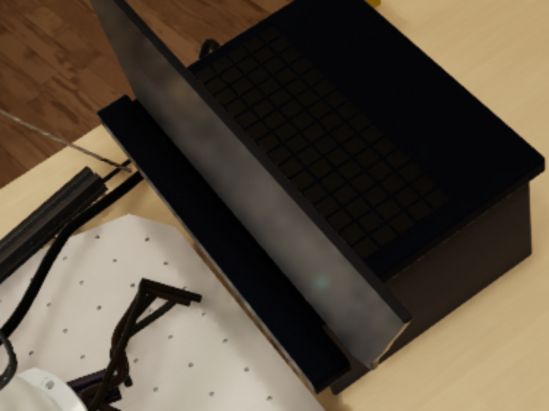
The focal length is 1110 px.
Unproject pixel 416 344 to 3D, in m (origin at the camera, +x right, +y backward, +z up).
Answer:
(0.134, -1.034, -0.131)

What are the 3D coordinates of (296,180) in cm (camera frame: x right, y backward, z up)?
(1.9, -97.6, 2.2)

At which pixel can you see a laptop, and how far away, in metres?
(401,155), 0.968 metres

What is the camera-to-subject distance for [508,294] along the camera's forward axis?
3.425 feet

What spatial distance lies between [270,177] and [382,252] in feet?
0.67

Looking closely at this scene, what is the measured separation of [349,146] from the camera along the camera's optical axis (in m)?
0.99

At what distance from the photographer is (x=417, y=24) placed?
1.27 m

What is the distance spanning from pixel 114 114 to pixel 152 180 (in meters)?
0.10

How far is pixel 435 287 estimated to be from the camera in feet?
3.26

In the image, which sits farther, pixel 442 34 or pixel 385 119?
pixel 442 34

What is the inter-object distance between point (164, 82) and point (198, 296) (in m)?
0.28

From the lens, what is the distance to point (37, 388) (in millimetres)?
1028

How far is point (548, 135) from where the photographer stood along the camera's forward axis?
1143 mm

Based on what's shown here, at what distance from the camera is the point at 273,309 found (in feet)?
2.96

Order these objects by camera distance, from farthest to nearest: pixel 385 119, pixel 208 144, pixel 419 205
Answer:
pixel 385 119 → pixel 419 205 → pixel 208 144

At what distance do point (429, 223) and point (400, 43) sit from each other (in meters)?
0.21

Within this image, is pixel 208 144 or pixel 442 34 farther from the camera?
pixel 442 34

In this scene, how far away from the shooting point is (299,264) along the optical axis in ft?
2.74
